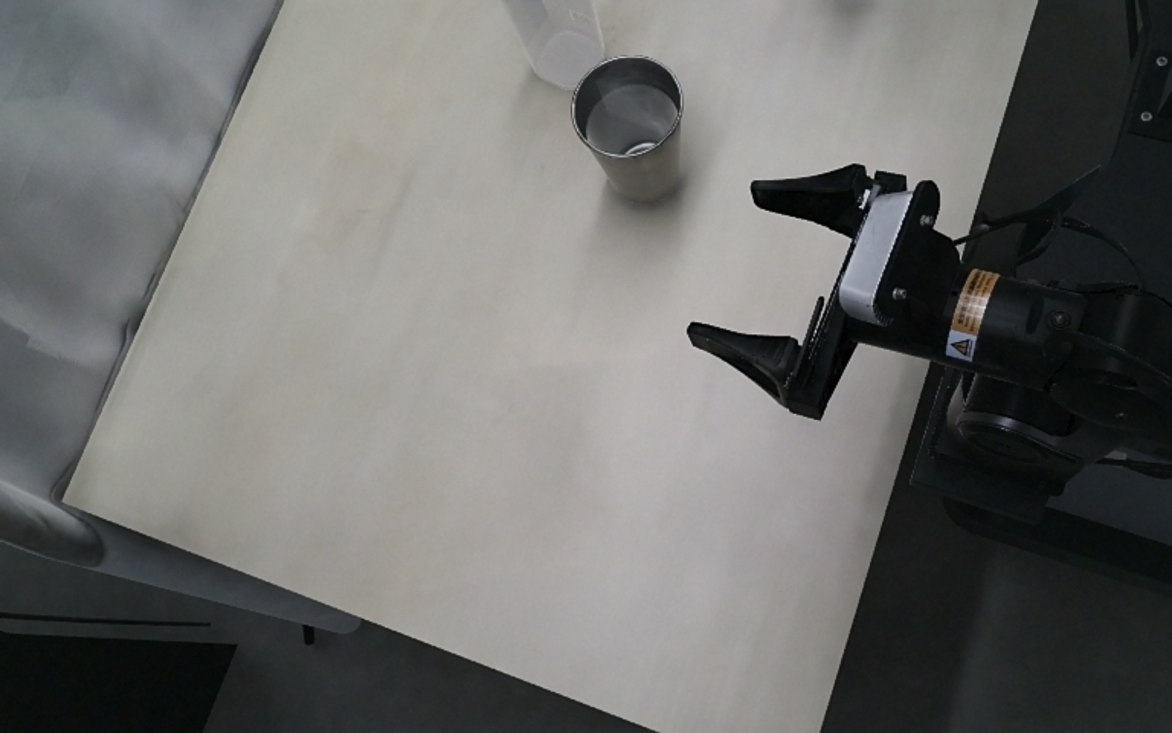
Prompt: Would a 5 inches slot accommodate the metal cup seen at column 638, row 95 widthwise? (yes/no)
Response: Yes.

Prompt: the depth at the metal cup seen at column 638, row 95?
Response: About 36.0 inches.

